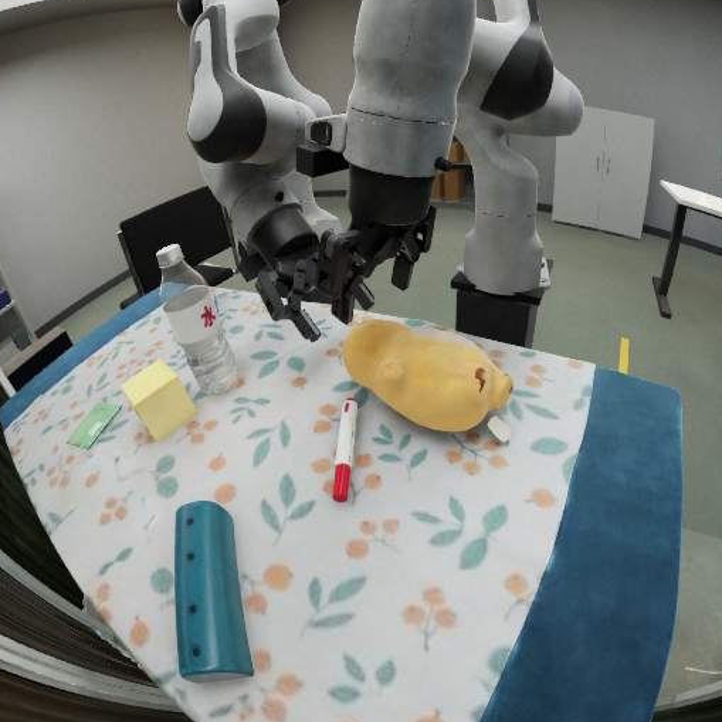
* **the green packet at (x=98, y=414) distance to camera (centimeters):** 51.8
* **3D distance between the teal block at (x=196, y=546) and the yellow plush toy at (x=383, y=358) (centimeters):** 26.3
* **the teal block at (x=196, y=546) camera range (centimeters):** 28.6
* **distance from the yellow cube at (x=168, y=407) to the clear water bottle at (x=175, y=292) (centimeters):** 15.0
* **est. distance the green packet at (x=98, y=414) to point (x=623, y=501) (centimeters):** 72.8
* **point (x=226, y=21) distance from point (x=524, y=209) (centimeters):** 52.3
